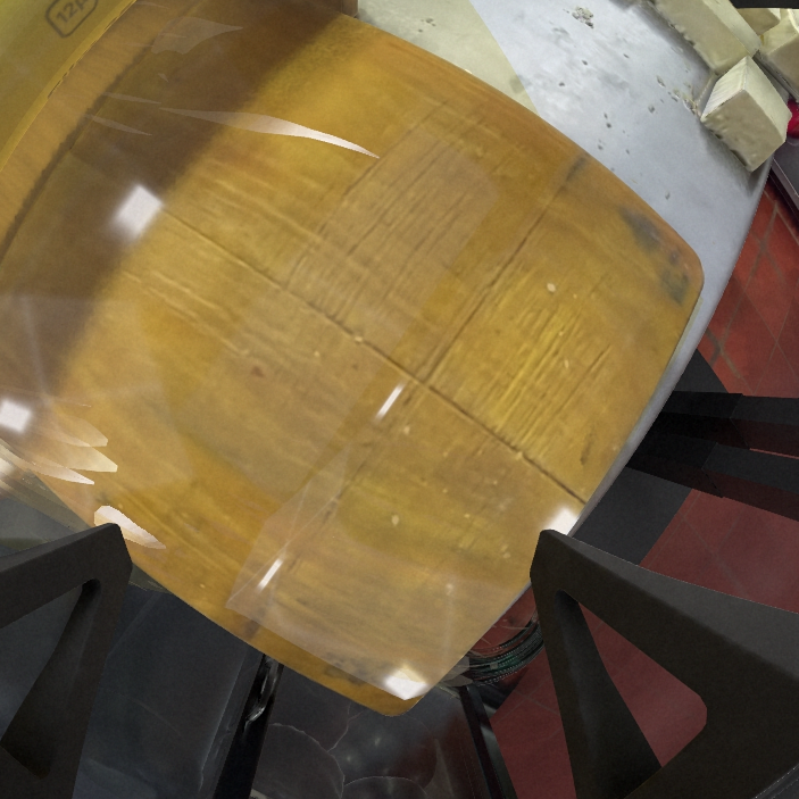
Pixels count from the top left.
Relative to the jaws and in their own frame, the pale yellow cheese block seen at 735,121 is 307mm to the right, 208mm up and 191mm forward.
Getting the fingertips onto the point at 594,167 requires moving 148mm to the right, 125mm up and 168mm forward.
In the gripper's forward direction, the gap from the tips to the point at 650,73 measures 238mm.
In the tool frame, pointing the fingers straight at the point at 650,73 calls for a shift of 251mm to the right and 245mm up.
